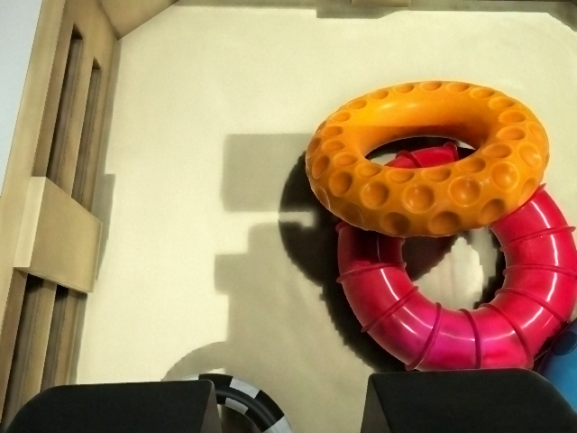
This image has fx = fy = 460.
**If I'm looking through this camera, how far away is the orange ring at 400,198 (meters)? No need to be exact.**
0.15 m

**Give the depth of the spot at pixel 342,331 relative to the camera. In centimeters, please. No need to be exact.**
19 cm

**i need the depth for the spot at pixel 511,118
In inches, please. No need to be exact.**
6 in

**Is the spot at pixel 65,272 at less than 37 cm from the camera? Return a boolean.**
true

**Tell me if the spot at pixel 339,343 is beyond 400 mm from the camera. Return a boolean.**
false

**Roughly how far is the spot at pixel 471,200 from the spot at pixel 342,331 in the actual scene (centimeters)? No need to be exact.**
8 cm

